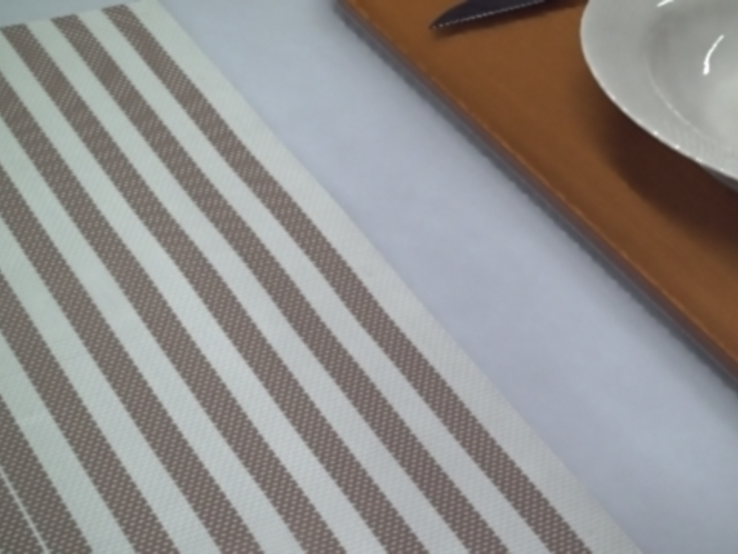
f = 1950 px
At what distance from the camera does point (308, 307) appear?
about 0.67 m
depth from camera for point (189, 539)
about 0.58 m
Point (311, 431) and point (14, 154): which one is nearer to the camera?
point (311, 431)
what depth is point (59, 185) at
about 0.72 m
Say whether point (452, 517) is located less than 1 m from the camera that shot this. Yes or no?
yes
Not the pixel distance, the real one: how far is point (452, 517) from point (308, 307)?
about 0.11 m
